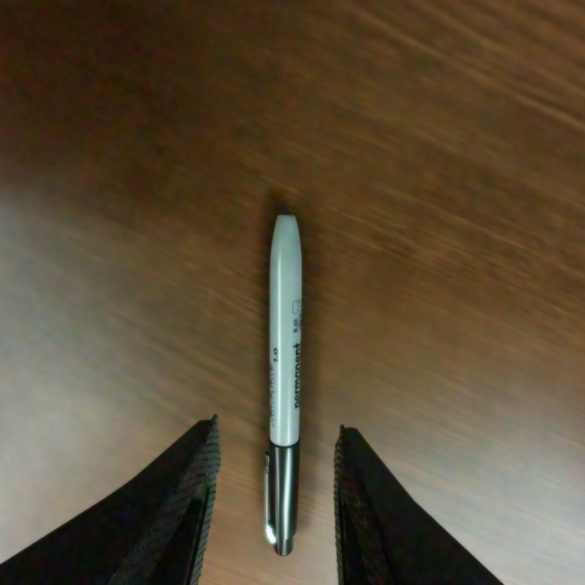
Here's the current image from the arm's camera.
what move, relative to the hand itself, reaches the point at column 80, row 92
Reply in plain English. About 7.4 cm left, 8.8 cm up and 7.1 cm forward.
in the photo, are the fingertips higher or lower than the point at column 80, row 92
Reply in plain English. In the photo, the fingertips appear lower than the point at column 80, row 92.
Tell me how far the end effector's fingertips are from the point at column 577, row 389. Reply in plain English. 12.9 cm.
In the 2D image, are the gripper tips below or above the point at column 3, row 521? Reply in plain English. In the 2D image, the gripper tips are above the point at column 3, row 521.
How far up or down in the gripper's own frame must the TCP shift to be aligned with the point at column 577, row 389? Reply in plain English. For the arm to point straight at the point at column 577, row 389, its up/down shift in gripper coordinates is 2.0 cm down.
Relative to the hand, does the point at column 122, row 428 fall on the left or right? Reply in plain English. My answer: left.
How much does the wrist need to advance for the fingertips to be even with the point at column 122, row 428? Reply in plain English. I'd say 4.8 cm.
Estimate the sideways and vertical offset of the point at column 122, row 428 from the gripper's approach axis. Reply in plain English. To line the gripper up with the point at column 122, row 428 in its own frame, it should move 7.0 cm left and 4.1 cm down.
